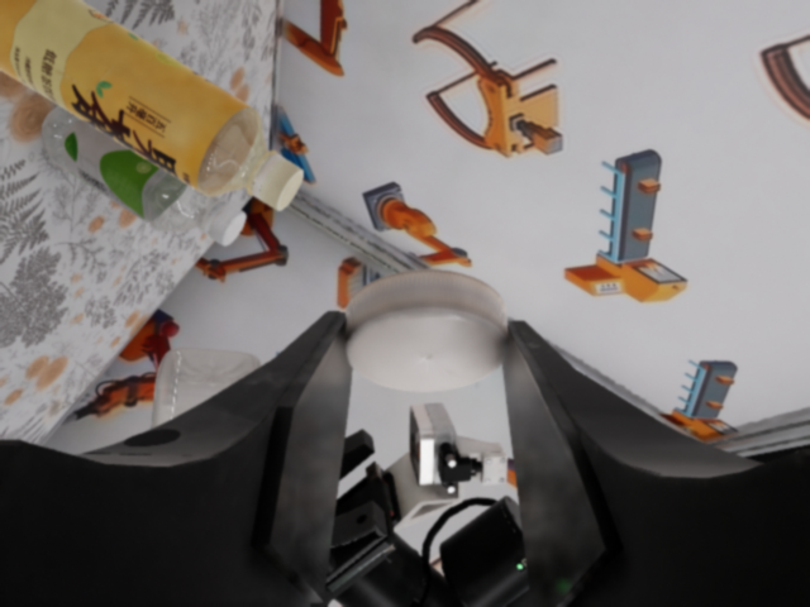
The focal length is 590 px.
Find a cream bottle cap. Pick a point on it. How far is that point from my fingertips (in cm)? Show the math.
Where the fingertips would meet: at (424, 310), depth ≈ 14.4 cm
Cream bottle cap: at (282, 189), depth ≈ 35.7 cm
Ahead = object depth - fingertip depth = 35.7 - 14.4 = 21.3 cm
Right of the fingertips ≈ -7.8 cm
Down from the fingertips ≈ -7.1 cm
Total distance = √(ahead² + right² + down²) = √(21.3² + (-7.8)² + (-7.1)²) = 23.8 cm
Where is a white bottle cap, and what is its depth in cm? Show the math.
Pixel: (227, 224)
Opposite edges: (216, 242), (238, 208)
Size in pixels = √((238 - 216)² + (242 - 208)²) = 40 px
Actual size ≈ 3.2 cm
Distance = focal length × actual size / size in pixels = 590 × 3.2 / 40 = 47.2 cm
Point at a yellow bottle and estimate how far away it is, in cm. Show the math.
Pixel: (113, 98)
Opposite edges: (107, 135), (160, 49)
Size in pixels = √((160 - 107)² + (135 - 49)²) = 101 px
Actual size ≈ 6.1 cm
Distance = focal length × actual size / size in pixels = 590 × 6.1 / 101 = 35.6 cm
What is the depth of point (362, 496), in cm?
38.1
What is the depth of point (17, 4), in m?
0.34
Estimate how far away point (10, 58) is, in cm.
34.9
